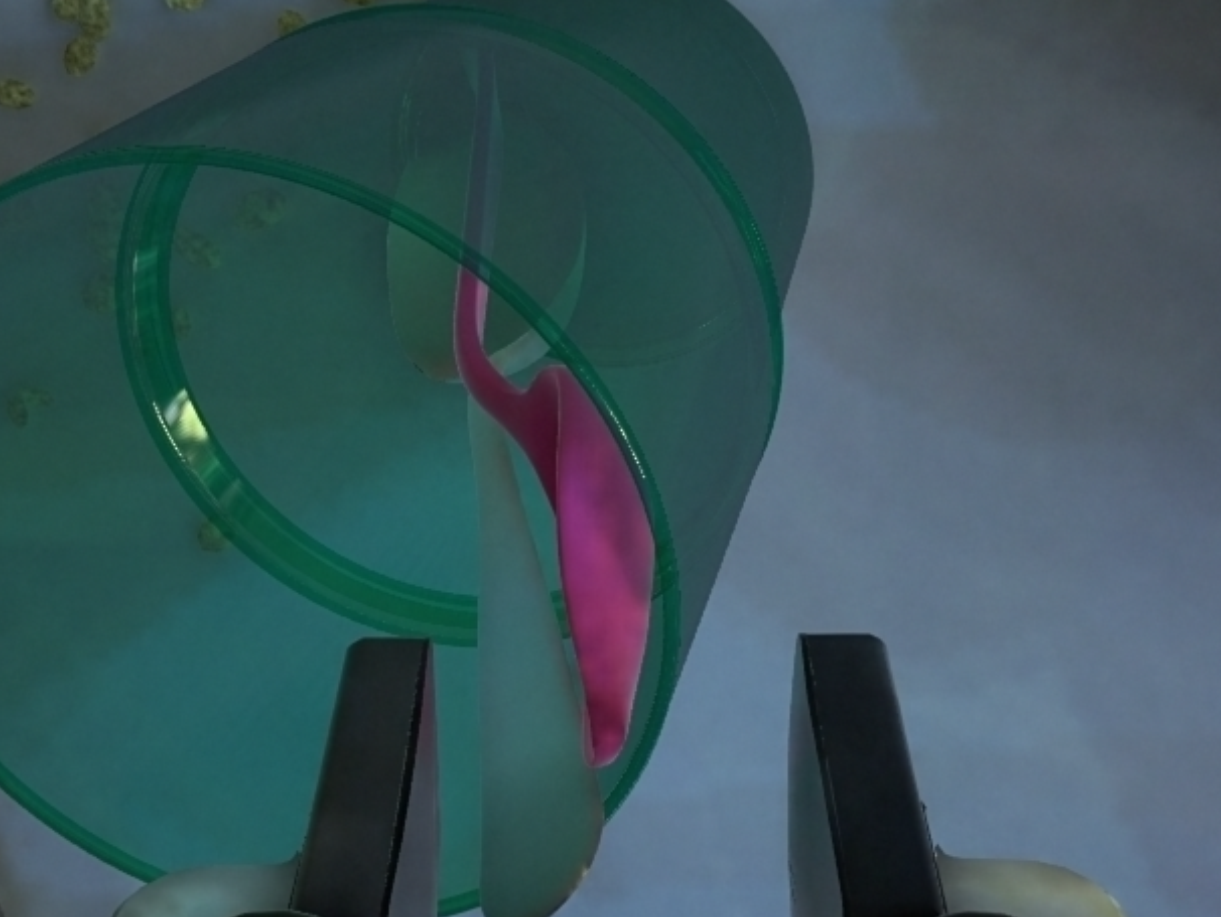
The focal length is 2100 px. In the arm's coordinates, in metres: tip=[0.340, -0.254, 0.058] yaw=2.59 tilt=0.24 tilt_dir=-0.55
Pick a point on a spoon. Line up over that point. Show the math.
Spoon: pixel (540, 778)
Where the gripper would land: (664, 606)
Error right in the image ≈ -0.013 m
Error up in the image ≈ -0.023 m
Image right, in the arm's axes = (cos(yaw), sin(yaw)) = (cos(2.59), sin(2.59)) = (-0.852, 0.524)
Image up, in the arm's axes = (-sin(yaw), cos(yaw)) = (-0.524, -0.852)
Move = error right · image right + error up · image up = -0.013 · (-0.852, 0.524) + (-0.023) · (-0.524, -0.852) = (0.023, 0.013) m
Target = tip + move = (0.340, -0.254) + (0.023, 0.013) = (0.363, -0.241) m
Length of the move = √(0.023² + 0.013²) = 0.026 m
Lined up already (within 0.02 m)? 0.026 ≥ 0.02, so no
